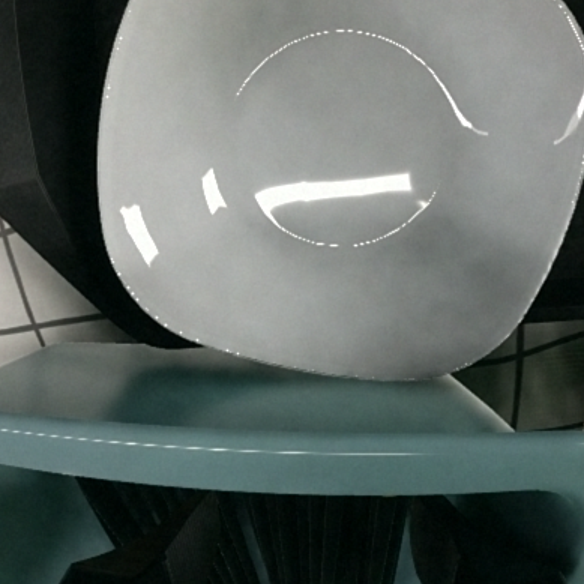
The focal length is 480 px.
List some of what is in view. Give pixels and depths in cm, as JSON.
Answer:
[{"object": "white dish", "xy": [331, 174], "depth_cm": 13.6}]

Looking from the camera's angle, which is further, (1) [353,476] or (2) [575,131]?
(2) [575,131]

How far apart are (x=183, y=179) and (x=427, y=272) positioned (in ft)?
0.25

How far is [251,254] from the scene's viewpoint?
0.466 ft

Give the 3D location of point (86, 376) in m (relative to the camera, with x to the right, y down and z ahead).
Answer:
(-0.063, 0.024, 0.135)

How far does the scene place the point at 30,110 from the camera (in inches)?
4.49

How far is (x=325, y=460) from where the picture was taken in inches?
2.97

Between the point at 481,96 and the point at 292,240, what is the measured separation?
2.76 inches

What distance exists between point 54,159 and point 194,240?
49 millimetres

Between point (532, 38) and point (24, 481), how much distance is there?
23.4 centimetres

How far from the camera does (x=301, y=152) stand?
134 mm

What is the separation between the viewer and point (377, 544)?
0.515 feet

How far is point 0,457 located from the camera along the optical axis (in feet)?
0.27

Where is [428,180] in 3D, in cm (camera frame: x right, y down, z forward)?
(4.0, -3.3, 13.4)

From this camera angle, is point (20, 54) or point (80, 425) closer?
point (80, 425)

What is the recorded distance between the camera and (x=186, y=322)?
130 mm

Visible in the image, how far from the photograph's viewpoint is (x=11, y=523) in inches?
6.24
